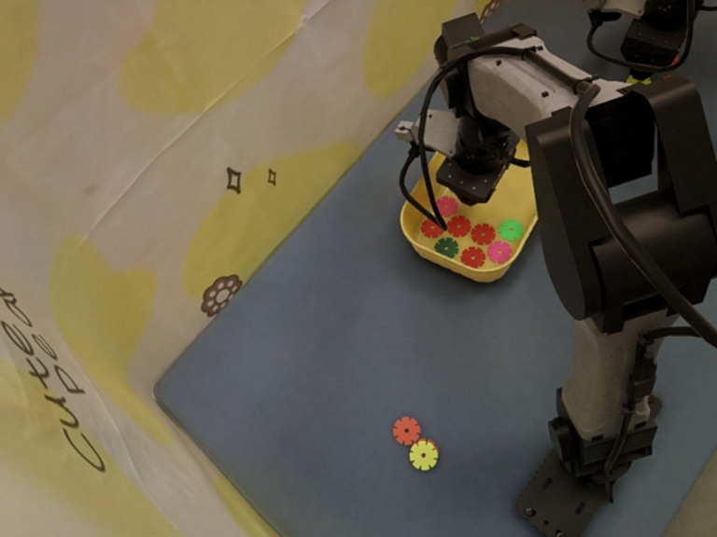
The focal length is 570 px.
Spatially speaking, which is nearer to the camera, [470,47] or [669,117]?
[669,117]

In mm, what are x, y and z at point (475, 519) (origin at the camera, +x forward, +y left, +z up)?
(645, -134, -287)

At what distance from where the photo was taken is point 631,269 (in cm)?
32.6

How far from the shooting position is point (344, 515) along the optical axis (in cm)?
67.3

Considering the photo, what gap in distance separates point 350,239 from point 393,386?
224 mm

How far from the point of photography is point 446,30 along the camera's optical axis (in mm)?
588

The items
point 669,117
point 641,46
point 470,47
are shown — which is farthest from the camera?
point 641,46

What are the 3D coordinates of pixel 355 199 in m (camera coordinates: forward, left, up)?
(0.845, 0.005, 0.103)

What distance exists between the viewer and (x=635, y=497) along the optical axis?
0.624 metres

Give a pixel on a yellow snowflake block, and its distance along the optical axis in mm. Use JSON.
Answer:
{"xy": [418, 449], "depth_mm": 682}

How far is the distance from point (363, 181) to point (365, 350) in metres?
0.263

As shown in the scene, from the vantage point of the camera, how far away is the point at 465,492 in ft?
2.159

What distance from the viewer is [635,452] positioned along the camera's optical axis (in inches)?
22.21

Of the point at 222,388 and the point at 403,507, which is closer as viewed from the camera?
the point at 403,507

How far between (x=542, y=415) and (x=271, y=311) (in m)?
0.382

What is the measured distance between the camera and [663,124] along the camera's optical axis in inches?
12.33

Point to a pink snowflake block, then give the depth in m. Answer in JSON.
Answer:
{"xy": [496, 255], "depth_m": 0.763}

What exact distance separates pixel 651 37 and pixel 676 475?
0.525 meters

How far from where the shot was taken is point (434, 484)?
66.8 cm
